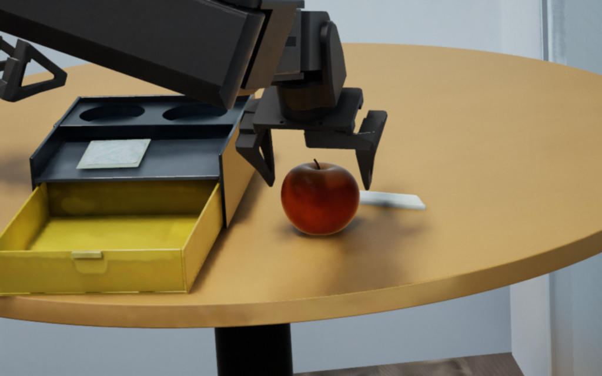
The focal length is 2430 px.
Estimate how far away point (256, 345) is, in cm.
283.3
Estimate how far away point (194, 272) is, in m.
2.388
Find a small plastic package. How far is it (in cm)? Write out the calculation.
Position in the image: (122, 150)
Edge pixels: (83, 154), (144, 152)
Apparent size = sqrt((144 - 83)^2 + (154 - 152)^2) = 61 px
Real size ≈ 6.6 cm
Distance from the camera = focal length * real size / apparent size = 2430 * 6.6 / 61 = 262.9 cm
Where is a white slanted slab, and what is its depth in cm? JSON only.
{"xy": [404, 204], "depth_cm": 257.0}
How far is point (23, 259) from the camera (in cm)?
236.0
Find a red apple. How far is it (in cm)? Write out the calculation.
Position in the image: (310, 195)
Edge pixels: (281, 188), (358, 208)
Apparent size = sqrt((358 - 281)^2 + (208 - 188)^2) = 80 px
Real size ≈ 8.1 cm
Distance from the camera = focal length * real size / apparent size = 2430 * 8.1 / 80 = 246.0 cm
